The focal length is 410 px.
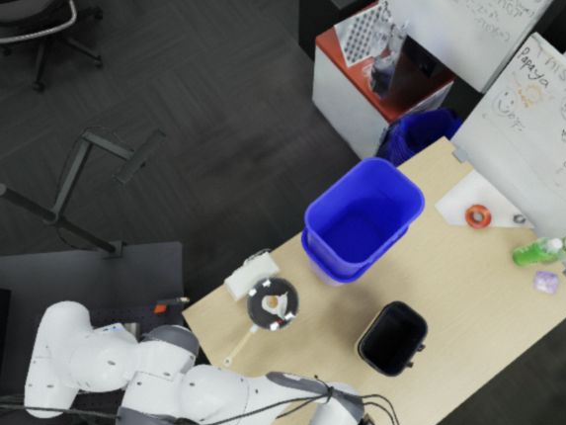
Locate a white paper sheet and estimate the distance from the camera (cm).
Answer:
[454,203], 146.2 cm

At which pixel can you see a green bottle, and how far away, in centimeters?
(537, 252), 124.9 centimeters

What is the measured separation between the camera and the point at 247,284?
1335mm

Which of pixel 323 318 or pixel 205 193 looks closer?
pixel 323 318

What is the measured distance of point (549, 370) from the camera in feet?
6.472

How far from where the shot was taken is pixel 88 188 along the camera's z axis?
232.5 centimetres

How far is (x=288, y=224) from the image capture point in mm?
2229

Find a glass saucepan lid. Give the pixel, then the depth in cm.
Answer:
(281,302), 127.1 cm

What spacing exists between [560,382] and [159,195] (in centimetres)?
225.6

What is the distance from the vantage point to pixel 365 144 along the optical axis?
2.151 meters

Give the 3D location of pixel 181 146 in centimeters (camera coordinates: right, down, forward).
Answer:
(-60.2, -38.9, 239.3)

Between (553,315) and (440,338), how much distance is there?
0.386 metres

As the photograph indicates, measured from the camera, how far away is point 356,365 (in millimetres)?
1305

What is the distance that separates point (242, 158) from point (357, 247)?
124.6cm

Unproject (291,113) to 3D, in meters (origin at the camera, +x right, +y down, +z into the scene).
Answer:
(0.054, -0.602, 2.445)

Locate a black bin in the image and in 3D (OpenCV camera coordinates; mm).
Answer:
(393, 334), at (348, 383, 1281)

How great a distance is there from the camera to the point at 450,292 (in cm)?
136.8

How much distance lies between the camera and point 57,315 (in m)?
0.949

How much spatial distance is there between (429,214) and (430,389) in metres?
0.577

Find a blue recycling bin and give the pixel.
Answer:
(347, 220)

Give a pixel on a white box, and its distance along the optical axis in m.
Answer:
(238,280), 1.339 m

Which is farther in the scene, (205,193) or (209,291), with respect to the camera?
(205,193)

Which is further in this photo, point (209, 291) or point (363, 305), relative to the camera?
point (209, 291)
